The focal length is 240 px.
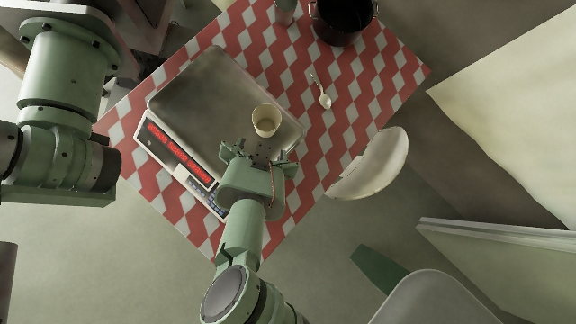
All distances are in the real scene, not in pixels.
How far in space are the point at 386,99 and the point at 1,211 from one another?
1.936 m

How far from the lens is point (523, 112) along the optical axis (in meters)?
0.753

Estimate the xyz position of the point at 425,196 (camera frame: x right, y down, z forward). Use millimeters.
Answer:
(884, 223, 1559)

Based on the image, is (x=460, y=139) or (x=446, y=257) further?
(x=446, y=257)

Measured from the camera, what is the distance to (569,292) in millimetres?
973

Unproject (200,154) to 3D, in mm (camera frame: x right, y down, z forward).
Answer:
(-213, -19, 587)

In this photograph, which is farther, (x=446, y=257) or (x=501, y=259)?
(x=446, y=257)

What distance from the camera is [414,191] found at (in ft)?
5.098

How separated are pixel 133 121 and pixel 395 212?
1.460m

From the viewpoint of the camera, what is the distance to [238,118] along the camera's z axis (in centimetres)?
61.8

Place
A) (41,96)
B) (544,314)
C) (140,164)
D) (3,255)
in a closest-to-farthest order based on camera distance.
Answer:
(3,255)
(41,96)
(140,164)
(544,314)

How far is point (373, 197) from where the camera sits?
151.7 cm

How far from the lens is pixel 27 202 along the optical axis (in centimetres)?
33.0

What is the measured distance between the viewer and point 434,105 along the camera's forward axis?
1043 millimetres

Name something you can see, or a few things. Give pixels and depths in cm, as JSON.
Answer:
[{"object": "steel spoon", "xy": [325, 101], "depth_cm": 75.6}, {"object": "black cooking pot", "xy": [330, 22], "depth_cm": 79.1}, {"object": "cream cup", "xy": [271, 119], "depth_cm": 61.9}]

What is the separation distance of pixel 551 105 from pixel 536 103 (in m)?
0.031

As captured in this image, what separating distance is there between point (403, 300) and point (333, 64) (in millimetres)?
761

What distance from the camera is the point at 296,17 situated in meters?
0.780
